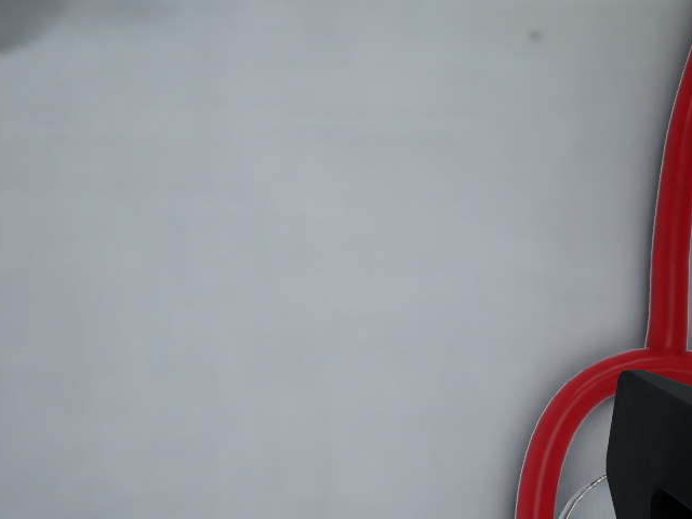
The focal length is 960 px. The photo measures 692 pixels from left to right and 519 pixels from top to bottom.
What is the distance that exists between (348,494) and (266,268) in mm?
56

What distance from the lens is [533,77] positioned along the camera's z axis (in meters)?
0.241

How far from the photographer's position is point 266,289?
0.225m

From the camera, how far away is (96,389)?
0.219 metres

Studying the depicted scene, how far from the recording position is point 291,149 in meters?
0.235

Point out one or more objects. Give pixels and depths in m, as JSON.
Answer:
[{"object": "stethoscope hose", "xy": [664, 341], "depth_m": 0.213}]

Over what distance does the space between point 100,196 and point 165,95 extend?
3.1cm

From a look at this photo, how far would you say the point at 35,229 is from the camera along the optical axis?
0.229m

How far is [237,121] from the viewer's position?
23.7cm

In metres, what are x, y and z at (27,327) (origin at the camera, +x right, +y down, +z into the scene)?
(-0.075, 0.016, 0.223)

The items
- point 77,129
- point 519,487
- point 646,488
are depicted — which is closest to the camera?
point 646,488

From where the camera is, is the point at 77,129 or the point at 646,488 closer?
the point at 646,488

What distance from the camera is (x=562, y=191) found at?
0.762 feet

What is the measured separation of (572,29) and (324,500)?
0.132 meters

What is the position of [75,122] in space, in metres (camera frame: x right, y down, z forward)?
(-0.068, -0.034, 0.237)

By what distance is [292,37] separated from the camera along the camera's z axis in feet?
0.800

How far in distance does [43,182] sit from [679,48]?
162 millimetres

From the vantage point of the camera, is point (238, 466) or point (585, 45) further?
point (585, 45)
